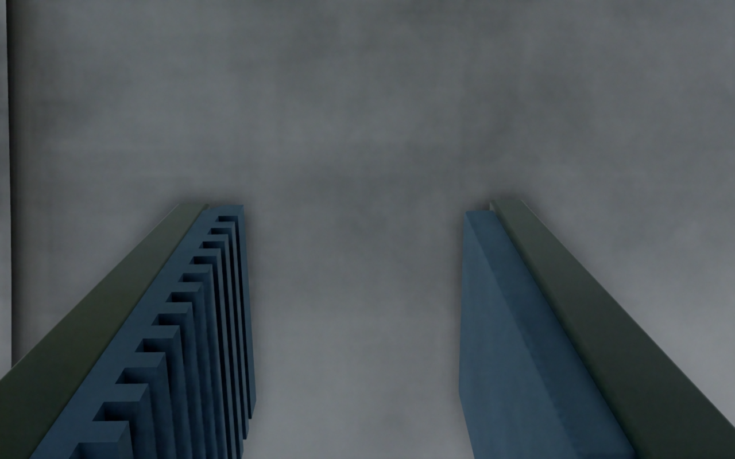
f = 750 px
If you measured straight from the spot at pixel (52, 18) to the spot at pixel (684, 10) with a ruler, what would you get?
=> It's about 3.2 in.
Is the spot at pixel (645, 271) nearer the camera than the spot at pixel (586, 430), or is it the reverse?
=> The spot at pixel (586, 430) is nearer.
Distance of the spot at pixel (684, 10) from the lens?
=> About 3.8 in.
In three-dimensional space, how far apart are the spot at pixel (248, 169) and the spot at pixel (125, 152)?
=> My estimate is 0.7 in.
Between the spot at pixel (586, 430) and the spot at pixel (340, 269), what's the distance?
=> roughly 2.7 in
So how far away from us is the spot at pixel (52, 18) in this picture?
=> Around 3.8 in.
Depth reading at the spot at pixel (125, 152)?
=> Maybe 4.0 in.
